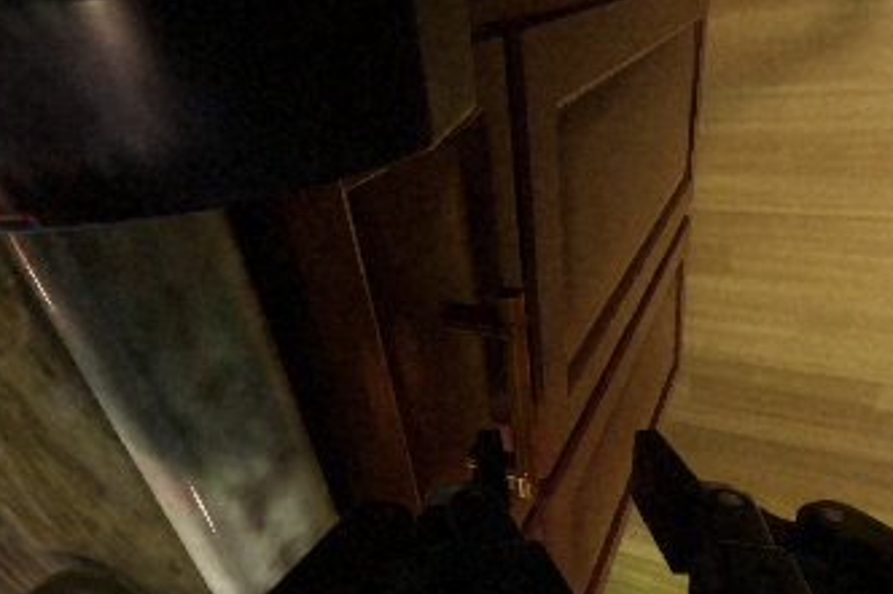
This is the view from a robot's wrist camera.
Quick one: fingertip distance to the surface at column 628, row 229?
368 millimetres
Teleop check — nudging the hand 440 millimetres forward, would it still be short of the surface at column 566, row 415?
no
vertical offset, wrist-cam image, gripper line to the surface at column 525, row 143
up 101 millimetres
Ignoring left-right and up-down, how far ahead of the fingers along the approach axis is the surface at column 525, row 143?
140 millimetres
Lateral offset direction of the surface at column 566, row 415 relative to the TCP: left or right?
right
